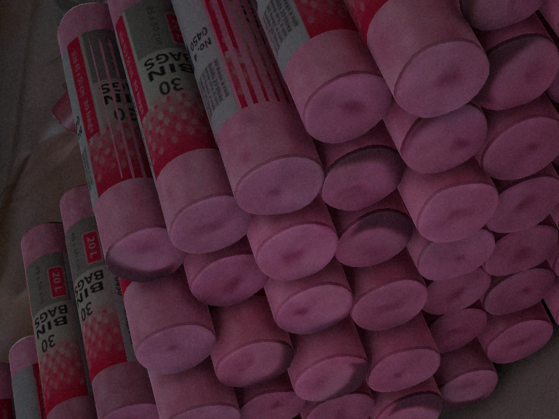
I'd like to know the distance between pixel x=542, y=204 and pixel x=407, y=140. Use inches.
The straight-line distance between pixel x=542, y=204 and pixel x=407, y=140 is 2.5 inches.
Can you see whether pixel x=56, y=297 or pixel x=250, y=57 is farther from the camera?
Looking at pixel x=56, y=297 and pixel x=250, y=57, the one further back is pixel x=56, y=297.
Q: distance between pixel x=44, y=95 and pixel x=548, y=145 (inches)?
Between pixel x=44, y=95 and pixel x=548, y=145, the distance is 18.4 inches.
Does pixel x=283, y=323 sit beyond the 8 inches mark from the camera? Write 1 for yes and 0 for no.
1
